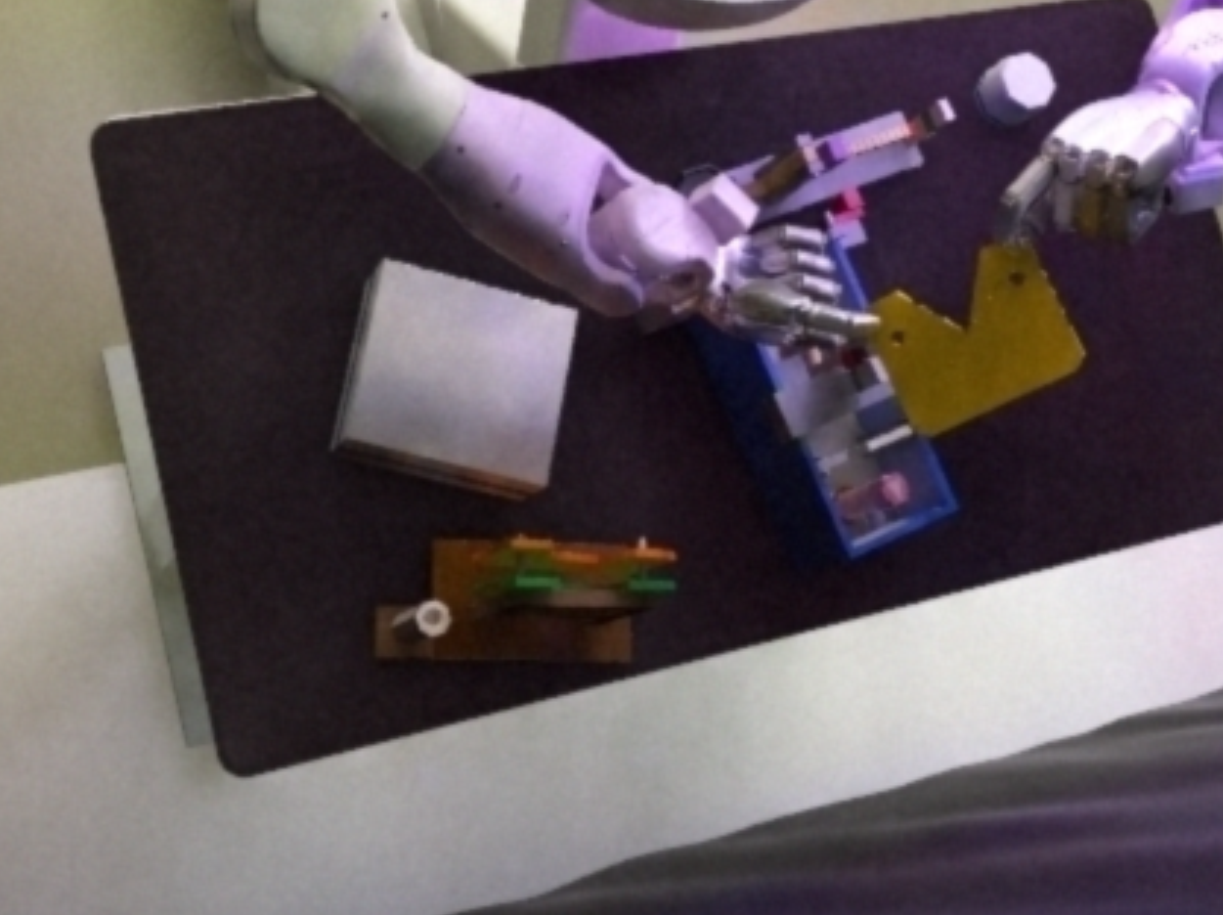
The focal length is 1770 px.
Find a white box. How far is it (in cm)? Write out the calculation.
Location: (473, 379)
Edges: (349, 354), (559, 405)
Apparent span = √((559 − 349)² + (405 − 354)²) = 216 px
True span ≈ 19.4 cm
Distance from the camera = focal length × true span / apparent span = 1770 × 19.4 / 216 = 159.0 cm
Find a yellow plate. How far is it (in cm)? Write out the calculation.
Location: (975, 382)
Edges: (889, 377), (1057, 296)
Apparent span = √((1057 − 889)² + (377 − 296)²) = 187 px
True span ≈ 15.0 cm
Distance from the camera = focal length × true span / apparent span = 1770 × 15.0 / 187 = 142.0 cm
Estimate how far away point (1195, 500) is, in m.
1.893
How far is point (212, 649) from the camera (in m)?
1.540
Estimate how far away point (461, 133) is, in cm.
133.6
